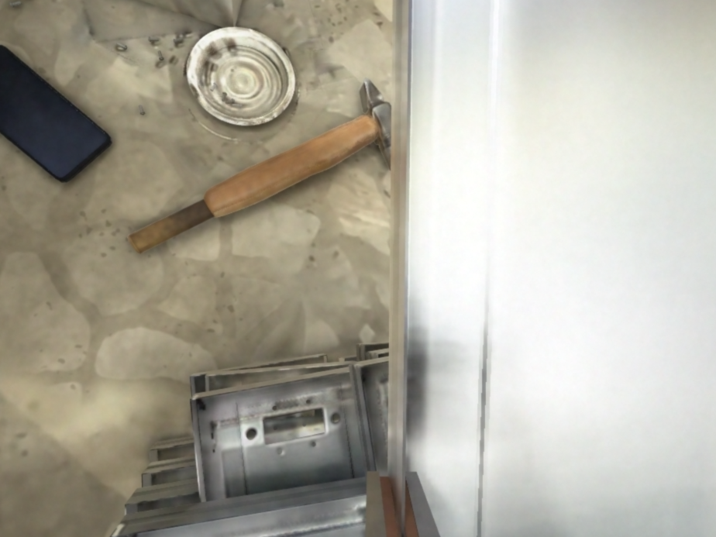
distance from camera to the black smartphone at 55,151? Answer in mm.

about 433 millimetres

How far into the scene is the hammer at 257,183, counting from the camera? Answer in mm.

about 455 millimetres

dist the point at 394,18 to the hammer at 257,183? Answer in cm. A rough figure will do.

about 36 centimetres

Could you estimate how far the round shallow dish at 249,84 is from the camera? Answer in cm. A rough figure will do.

about 51 centimetres

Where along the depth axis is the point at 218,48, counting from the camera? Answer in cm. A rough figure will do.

about 50 centimetres

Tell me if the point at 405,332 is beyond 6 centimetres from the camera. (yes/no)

yes

